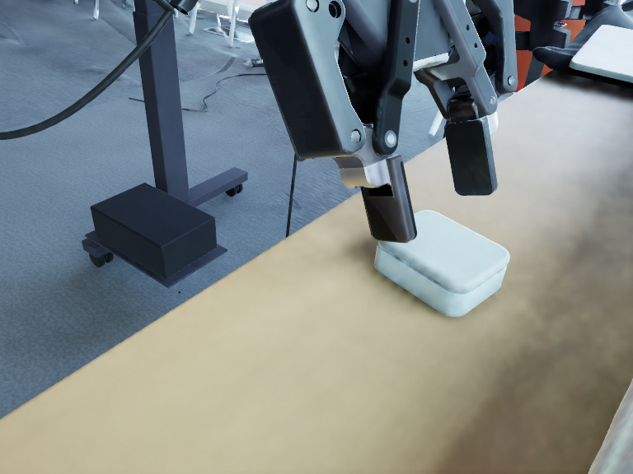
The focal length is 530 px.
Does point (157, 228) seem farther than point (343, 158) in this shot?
Yes

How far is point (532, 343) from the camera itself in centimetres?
22.7

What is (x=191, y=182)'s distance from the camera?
1743 millimetres

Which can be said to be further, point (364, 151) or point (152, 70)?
point (152, 70)

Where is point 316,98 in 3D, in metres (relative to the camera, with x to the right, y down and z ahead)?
(0.000, -0.049, 0.188)

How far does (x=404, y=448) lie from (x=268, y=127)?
2.053 meters

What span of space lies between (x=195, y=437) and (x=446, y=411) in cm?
9.0

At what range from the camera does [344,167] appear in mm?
217

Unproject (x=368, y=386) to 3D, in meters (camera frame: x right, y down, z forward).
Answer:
(0.020, 0.057, 0.202)

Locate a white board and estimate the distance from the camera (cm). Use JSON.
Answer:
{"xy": [616, 43], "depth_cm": 57.8}

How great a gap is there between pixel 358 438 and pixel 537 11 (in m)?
0.578

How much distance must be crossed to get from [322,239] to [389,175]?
0.246ft

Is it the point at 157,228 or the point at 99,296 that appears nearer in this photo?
the point at 157,228

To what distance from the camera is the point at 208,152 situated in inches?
76.11

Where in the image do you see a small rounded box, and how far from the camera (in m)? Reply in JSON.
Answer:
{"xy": [445, 280], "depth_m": 0.229}

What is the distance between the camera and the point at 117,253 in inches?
48.47

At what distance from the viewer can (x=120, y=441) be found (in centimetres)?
17.6

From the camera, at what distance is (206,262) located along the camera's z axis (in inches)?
48.21

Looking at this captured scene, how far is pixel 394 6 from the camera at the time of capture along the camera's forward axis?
0.205 metres
